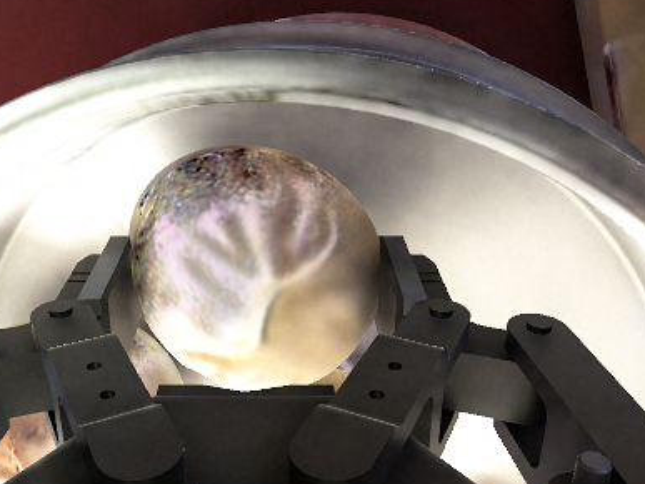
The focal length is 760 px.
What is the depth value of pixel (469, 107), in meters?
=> 0.14 meters
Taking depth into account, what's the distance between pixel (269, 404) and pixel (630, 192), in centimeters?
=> 8 centimeters
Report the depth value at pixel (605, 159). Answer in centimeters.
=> 14 centimeters
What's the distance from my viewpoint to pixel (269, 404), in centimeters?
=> 13 centimeters
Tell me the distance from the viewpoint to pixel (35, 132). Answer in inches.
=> 6 inches
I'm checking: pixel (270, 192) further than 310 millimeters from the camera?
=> No
